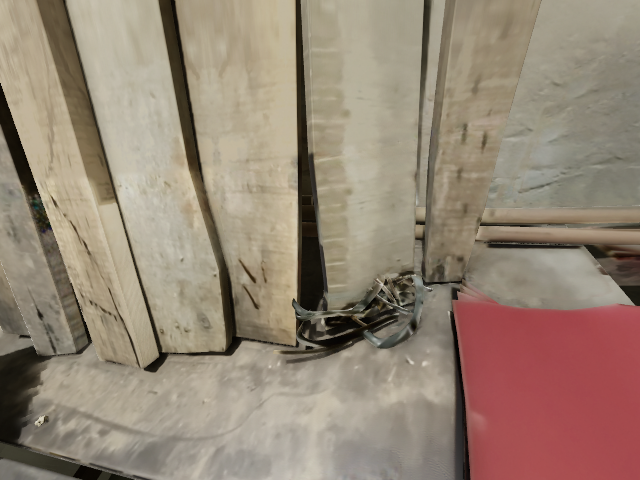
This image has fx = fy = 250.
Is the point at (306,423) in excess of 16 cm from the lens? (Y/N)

Y

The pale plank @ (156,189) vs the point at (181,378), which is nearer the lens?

The pale plank @ (156,189)

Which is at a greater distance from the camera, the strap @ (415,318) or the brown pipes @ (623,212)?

The brown pipes

